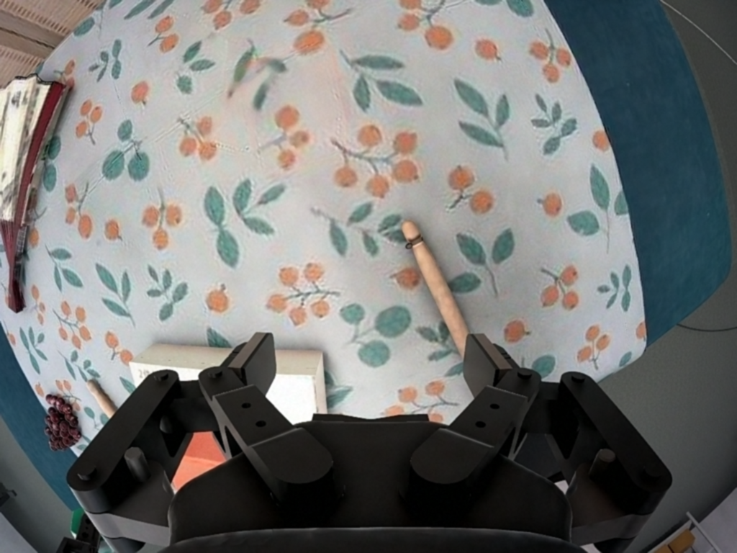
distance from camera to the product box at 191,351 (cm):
31.5
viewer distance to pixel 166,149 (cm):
28.3
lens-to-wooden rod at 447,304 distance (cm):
30.1
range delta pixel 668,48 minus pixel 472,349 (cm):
11.2
